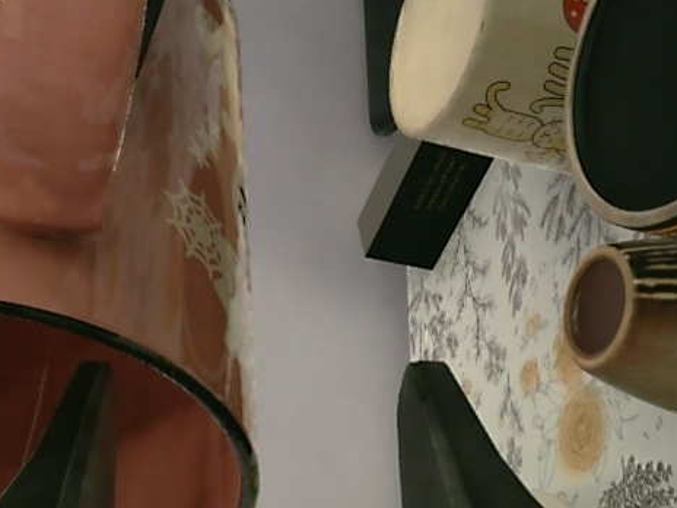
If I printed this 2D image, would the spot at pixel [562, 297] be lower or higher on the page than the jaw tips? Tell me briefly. The spot at pixel [562, 297] is higher in the 2D image.
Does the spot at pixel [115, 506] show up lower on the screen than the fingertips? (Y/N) Y.
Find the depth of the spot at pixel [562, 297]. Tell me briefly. Maybe 52.8 cm.
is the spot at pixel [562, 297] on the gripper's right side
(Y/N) Y.
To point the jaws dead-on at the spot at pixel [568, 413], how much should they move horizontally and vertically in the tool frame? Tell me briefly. Shift 15.3 cm to the right and 20.6 cm down.
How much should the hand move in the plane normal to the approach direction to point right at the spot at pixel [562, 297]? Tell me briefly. Move 15.8 cm to the right and 16.9 cm down.
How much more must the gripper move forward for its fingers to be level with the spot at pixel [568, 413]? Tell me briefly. Close to 26.7 cm.
